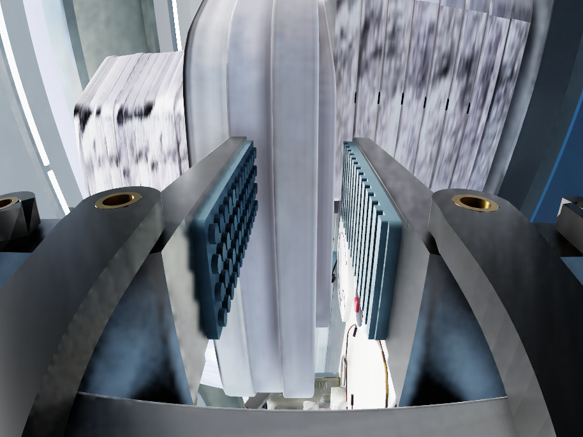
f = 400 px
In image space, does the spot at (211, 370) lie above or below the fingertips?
below
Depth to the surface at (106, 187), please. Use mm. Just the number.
467
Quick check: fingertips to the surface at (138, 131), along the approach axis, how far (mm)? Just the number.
348
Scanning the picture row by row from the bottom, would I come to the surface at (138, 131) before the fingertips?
no
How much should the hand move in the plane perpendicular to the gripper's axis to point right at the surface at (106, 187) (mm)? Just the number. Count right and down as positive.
(-255, 107)
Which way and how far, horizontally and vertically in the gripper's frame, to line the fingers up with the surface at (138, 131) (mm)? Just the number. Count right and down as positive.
(-199, 37)
